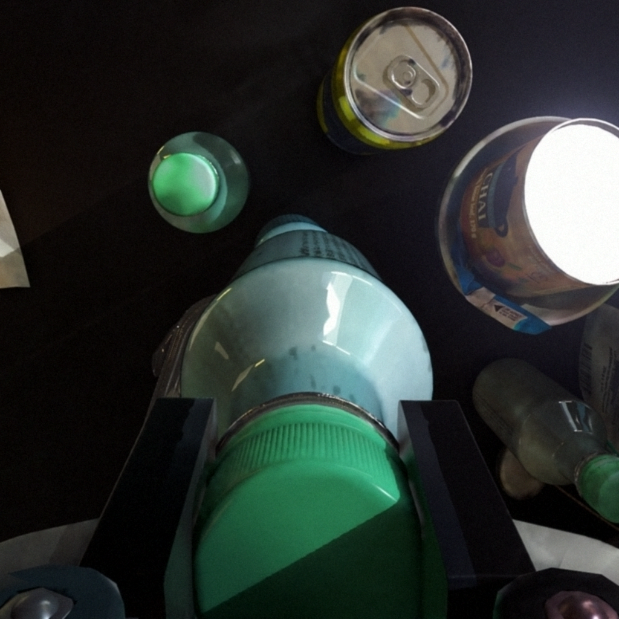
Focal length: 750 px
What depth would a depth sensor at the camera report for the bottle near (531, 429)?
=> 388mm
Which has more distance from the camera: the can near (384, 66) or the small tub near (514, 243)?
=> the small tub
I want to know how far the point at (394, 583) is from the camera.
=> 74mm
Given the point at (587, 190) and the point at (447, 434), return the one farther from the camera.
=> the point at (587, 190)
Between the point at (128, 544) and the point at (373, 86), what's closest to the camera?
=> the point at (128, 544)
